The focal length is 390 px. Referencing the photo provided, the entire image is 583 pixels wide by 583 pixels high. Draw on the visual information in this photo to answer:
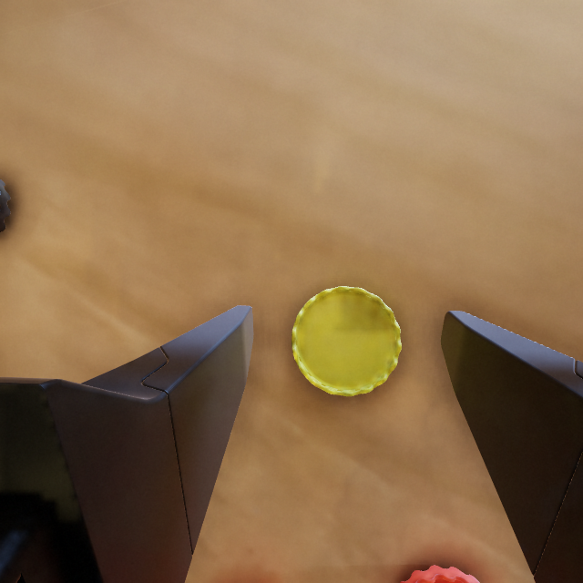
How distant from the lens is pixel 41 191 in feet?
0.44

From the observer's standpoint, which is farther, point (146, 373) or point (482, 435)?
point (482, 435)

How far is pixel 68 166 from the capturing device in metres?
0.13

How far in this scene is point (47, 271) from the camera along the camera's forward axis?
12.9 cm

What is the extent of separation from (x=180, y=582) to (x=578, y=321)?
0.12 m

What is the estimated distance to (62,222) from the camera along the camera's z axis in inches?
5.17

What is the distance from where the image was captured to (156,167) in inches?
5.21

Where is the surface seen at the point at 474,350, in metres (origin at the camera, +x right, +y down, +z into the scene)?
(0.040, 0.013, 0.087)

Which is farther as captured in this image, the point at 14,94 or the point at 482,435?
the point at 14,94

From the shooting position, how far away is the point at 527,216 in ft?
0.41

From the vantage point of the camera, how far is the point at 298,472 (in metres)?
0.12

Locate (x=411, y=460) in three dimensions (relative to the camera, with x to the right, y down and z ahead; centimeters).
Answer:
(3.5, 5.0, 11.6)

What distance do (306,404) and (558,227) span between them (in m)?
0.10

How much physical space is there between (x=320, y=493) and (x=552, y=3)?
0.18 m

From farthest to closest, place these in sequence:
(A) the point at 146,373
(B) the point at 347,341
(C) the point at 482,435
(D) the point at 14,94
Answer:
1. (D) the point at 14,94
2. (B) the point at 347,341
3. (C) the point at 482,435
4. (A) the point at 146,373

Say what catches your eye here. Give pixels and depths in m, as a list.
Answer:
- yellow disc [353,363]: 0.116 m

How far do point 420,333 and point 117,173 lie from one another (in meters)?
0.11

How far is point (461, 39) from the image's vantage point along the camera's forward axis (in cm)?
13.3
